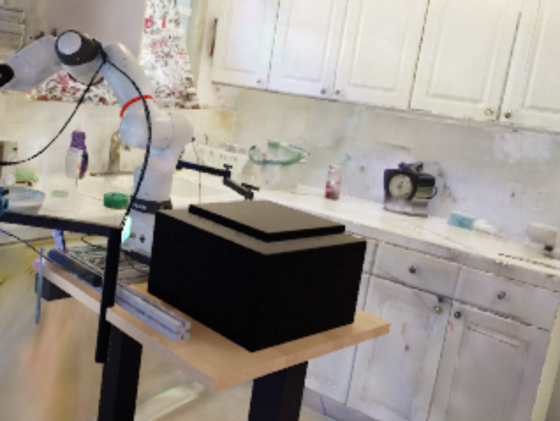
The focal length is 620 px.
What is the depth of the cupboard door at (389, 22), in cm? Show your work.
Real size ≈ 36.9 cm
Opposite edges: (346, 16), (422, 28)
Apparent size = √((422 − 346)² + (28 − 16)²) = 77 px
Depth = focal length × real size / apparent size = 620 × 36.9 / 77 = 297.1 cm
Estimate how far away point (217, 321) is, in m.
1.348
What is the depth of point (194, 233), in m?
1.398
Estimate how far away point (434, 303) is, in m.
2.444
